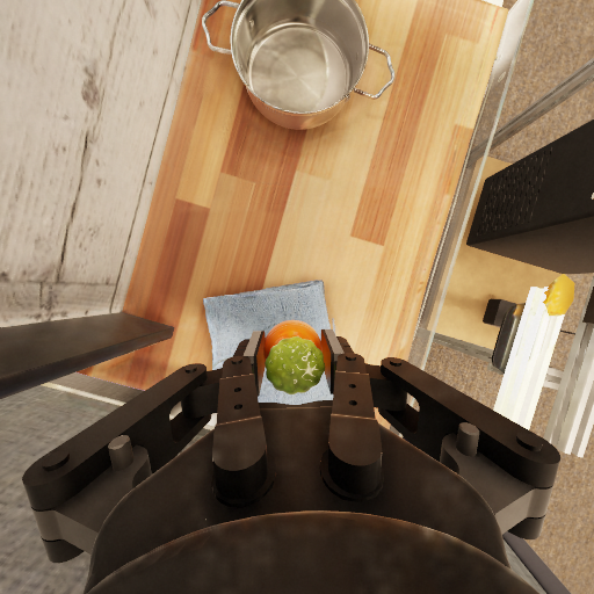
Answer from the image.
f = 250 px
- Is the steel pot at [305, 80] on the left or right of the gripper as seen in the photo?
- right
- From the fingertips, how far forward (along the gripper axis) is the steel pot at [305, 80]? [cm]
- roughly 10.0 cm
